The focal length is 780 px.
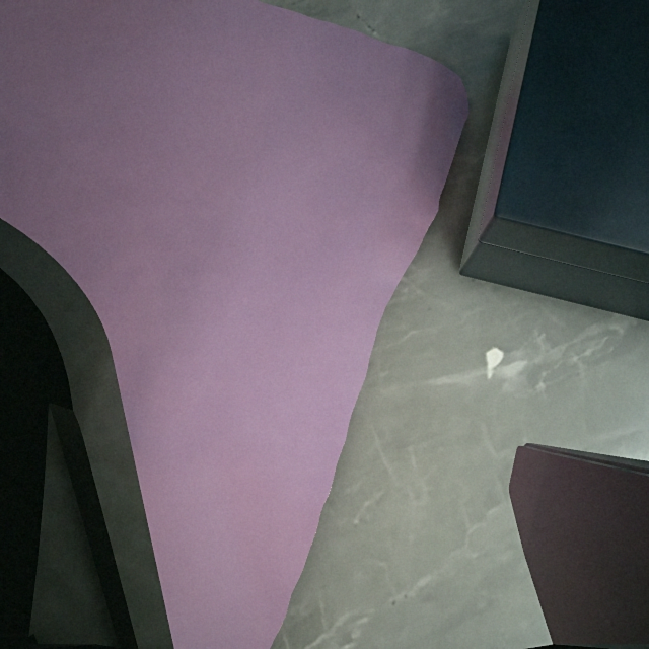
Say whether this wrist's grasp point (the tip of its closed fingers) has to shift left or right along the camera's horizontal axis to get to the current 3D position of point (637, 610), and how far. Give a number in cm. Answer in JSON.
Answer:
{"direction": "right", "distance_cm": 3.9}

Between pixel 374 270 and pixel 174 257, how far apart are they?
0.289ft

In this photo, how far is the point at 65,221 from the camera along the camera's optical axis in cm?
34.3

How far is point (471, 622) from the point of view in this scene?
0.31m

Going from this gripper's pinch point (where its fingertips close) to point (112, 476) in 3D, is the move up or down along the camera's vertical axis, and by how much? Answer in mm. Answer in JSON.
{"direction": "up", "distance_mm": 21}

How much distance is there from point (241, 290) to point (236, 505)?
91 millimetres

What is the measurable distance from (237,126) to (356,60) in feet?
0.21

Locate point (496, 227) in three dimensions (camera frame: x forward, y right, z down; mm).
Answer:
(280, 62, -35)

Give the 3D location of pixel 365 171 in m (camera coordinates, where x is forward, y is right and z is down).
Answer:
(0.349, 0.018, -0.069)

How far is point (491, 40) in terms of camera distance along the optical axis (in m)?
0.37

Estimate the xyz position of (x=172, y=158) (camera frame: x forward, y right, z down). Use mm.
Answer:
(351, -68, -75)

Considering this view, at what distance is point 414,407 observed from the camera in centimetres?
33.2

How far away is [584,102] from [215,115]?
0.536 ft

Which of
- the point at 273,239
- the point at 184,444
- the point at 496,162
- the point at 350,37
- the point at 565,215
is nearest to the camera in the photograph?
the point at 565,215

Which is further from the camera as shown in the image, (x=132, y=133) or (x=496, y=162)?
(x=132, y=133)

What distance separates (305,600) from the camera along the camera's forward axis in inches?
12.33

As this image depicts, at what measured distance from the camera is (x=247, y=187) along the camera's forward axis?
13.75 inches

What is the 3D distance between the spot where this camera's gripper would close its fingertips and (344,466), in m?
0.19

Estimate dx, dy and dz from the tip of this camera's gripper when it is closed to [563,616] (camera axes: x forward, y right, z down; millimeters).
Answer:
(-26, 38, 17)

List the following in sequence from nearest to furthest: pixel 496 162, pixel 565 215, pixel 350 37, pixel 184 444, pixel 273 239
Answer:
1. pixel 565 215
2. pixel 496 162
3. pixel 184 444
4. pixel 273 239
5. pixel 350 37

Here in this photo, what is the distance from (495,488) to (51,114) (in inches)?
10.10

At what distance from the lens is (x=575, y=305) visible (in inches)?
13.51

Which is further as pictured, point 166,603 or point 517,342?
point 517,342

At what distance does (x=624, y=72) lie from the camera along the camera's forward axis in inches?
11.21

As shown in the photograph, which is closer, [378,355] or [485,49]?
[378,355]

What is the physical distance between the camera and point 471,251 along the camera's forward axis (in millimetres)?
320
